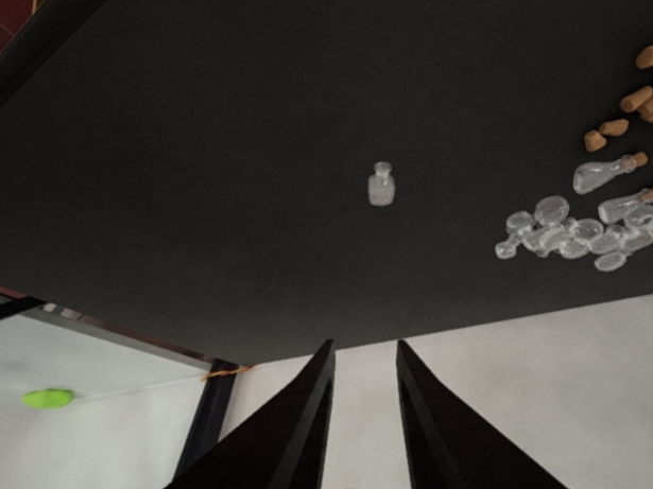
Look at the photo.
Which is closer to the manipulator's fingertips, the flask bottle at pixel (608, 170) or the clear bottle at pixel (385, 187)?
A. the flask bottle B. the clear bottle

B. the clear bottle

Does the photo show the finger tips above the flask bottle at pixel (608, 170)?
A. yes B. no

B. no

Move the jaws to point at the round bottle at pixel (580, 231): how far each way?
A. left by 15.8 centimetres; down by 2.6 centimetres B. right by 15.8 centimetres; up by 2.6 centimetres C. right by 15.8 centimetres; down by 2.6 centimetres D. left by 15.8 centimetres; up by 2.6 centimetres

B. right by 15.8 centimetres; up by 2.6 centimetres

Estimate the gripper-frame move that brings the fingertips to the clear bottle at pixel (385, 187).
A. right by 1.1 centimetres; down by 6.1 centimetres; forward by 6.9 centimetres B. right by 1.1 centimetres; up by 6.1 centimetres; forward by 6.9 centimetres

B. right by 1.1 centimetres; up by 6.1 centimetres; forward by 6.9 centimetres

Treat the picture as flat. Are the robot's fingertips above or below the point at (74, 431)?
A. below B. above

B. above

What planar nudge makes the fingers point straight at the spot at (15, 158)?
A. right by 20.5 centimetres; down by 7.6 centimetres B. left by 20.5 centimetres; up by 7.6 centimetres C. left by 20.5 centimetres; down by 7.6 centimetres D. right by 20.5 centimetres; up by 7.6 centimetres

B. left by 20.5 centimetres; up by 7.6 centimetres

